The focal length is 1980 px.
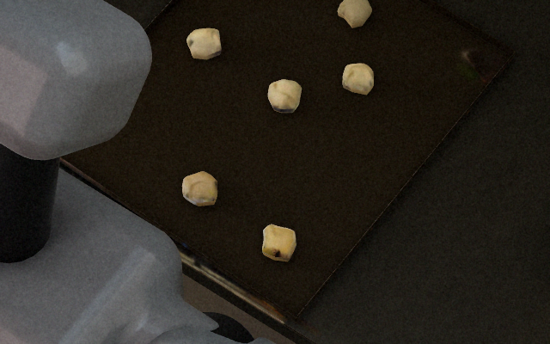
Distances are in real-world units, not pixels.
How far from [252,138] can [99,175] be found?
0.619ft

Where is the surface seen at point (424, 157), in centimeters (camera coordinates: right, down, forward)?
(17.8, -1.7, 236.2)

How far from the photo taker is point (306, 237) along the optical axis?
2308 mm

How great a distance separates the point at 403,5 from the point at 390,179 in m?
0.25

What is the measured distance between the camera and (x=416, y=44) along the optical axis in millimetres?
2443

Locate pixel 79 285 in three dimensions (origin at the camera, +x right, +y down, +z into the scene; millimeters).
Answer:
(-180, 104, 1815)

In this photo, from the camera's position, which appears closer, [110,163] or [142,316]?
[142,316]

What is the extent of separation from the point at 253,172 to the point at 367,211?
5.70 inches

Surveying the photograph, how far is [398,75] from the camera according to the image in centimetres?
242.0

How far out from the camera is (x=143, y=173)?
92.48 inches

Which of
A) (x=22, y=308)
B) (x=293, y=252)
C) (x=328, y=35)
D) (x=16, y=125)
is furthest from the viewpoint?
(x=328, y=35)

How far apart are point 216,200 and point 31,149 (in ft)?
2.56

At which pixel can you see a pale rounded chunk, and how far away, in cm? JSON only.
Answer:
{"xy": [283, 101], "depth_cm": 237.6}

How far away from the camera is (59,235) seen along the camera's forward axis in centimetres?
184.0

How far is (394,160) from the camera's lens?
236.0 cm

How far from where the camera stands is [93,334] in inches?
70.70

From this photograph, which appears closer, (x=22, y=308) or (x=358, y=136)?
(x=22, y=308)

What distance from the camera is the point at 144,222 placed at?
1.87 metres
